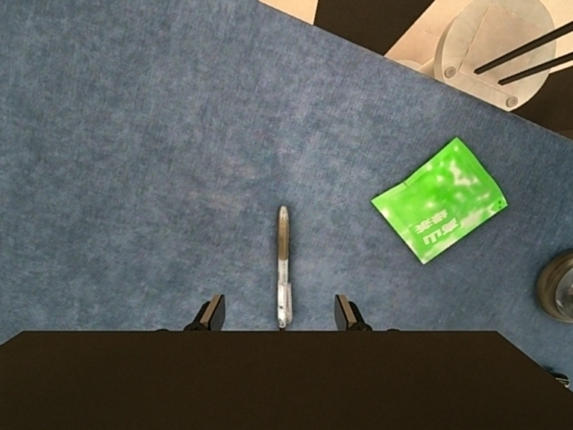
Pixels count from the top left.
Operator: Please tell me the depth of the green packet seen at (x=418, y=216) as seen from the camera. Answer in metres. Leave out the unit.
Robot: 0.254
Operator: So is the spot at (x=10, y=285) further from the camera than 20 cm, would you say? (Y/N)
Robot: Y.
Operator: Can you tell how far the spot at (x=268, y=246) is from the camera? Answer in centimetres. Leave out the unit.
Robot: 26.5
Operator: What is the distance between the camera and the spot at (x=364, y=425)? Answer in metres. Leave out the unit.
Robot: 0.031
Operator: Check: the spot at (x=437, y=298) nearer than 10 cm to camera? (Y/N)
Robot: N.
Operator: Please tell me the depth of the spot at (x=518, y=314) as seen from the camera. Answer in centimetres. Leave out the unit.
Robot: 28.3
